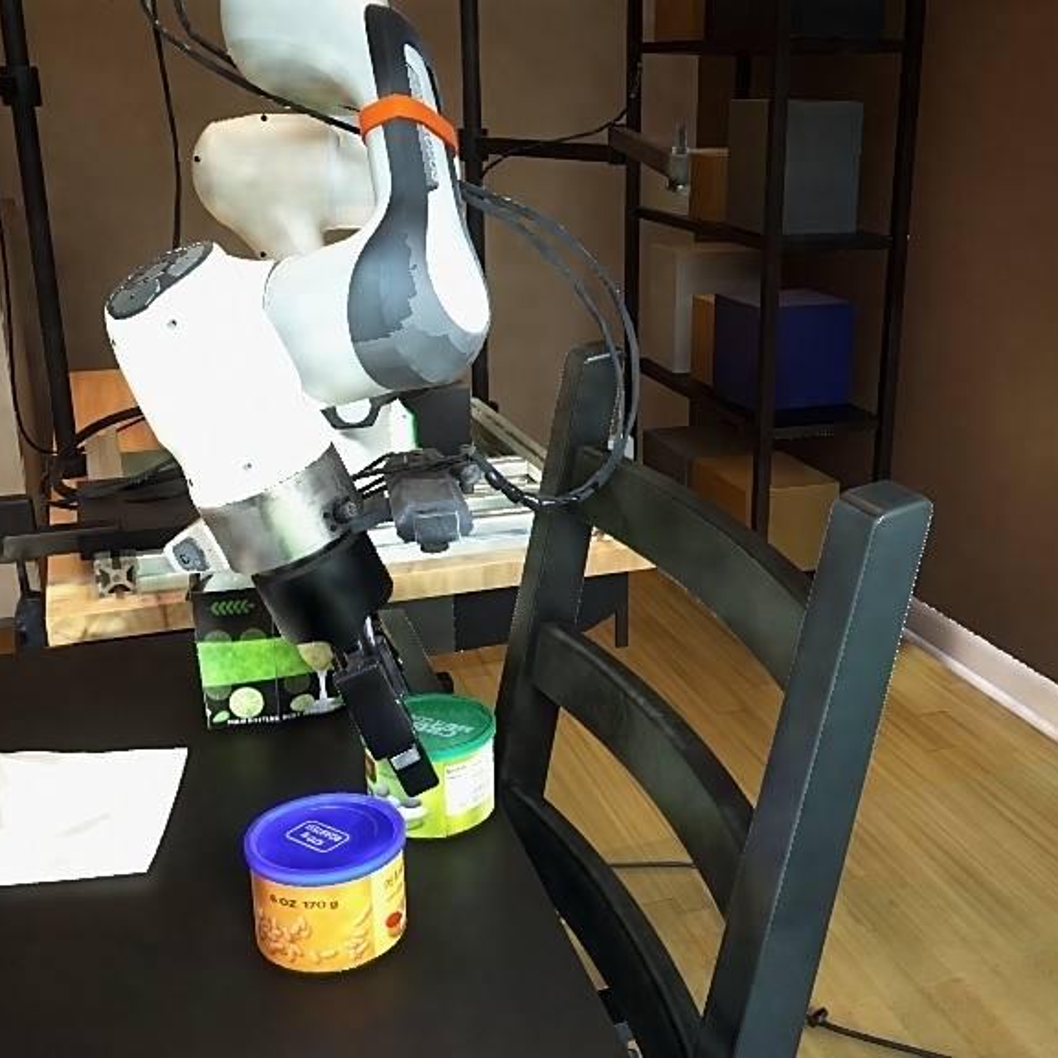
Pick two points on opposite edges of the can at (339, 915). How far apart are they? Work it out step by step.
Actual span ≈ 8.1 cm
Edge pixels: (255, 926), (405, 908)
Apparent span = √((405 − 255)² + (926 − 908)²) = 151 px
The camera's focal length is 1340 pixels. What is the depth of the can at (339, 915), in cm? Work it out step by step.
Depth = focal length × actual span / apparent span = 1340 × 8.1 / 151 = 71.9 cm
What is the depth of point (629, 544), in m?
0.852
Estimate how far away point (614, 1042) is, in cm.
67.8
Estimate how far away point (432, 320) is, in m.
0.770
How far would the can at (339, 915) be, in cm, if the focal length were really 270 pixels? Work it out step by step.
Depth = focal length × actual span / apparent span = 270 × 8.1 / 151 = 14.5 cm
